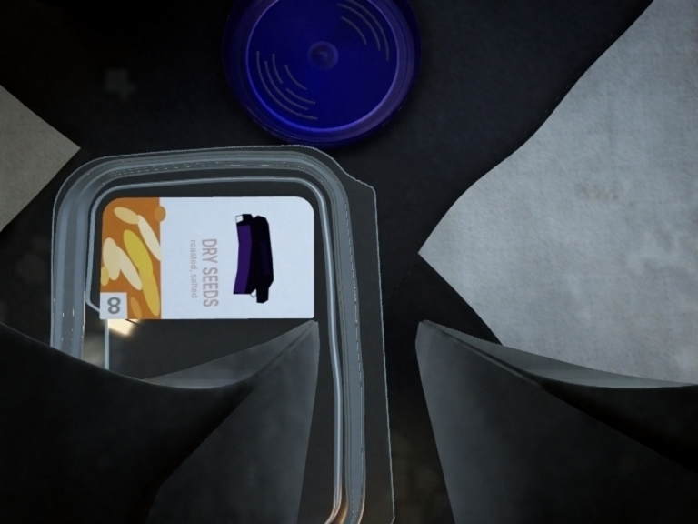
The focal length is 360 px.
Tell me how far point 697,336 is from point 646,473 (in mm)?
173

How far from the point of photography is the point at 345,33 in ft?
0.536

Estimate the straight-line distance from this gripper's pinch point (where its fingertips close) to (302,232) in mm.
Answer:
57

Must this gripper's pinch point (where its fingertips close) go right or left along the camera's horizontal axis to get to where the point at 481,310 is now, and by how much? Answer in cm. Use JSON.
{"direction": "right", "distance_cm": 5.0}

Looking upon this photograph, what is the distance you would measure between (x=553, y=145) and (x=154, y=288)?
0.180m

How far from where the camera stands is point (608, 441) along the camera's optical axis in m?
0.034

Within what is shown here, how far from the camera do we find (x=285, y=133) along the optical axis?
6.28 inches

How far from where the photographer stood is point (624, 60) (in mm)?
158

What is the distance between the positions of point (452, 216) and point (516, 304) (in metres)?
0.046

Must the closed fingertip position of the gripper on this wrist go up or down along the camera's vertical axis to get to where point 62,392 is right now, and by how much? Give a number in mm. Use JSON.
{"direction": "up", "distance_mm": 16}

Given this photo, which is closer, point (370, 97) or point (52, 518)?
point (52, 518)

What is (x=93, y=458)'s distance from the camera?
20 millimetres

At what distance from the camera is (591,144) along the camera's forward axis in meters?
0.158

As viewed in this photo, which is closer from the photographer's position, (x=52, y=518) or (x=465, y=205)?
(x=52, y=518)

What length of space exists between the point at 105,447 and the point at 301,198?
0.139 metres

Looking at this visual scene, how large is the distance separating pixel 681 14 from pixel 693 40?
0.012 m

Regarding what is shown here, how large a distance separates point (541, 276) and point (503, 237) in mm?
22

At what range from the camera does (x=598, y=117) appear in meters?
0.157

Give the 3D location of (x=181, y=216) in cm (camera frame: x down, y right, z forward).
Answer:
(-1.9, -7.1, 15.3)

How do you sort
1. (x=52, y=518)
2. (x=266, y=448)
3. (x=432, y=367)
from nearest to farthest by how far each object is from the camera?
(x=52, y=518)
(x=266, y=448)
(x=432, y=367)

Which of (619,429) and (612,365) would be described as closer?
(619,429)

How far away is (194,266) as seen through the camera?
0.152 meters

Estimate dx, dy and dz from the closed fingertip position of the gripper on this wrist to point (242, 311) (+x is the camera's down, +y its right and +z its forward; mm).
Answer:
(-2, -50, 35)

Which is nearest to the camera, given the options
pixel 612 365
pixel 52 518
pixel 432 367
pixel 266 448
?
pixel 52 518

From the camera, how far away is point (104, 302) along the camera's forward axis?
0.494ft

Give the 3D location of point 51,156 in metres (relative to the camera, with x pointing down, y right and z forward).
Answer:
(-0.046, -0.129, 0.158)

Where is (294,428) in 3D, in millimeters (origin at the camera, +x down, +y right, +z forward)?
(34, -11, 73)
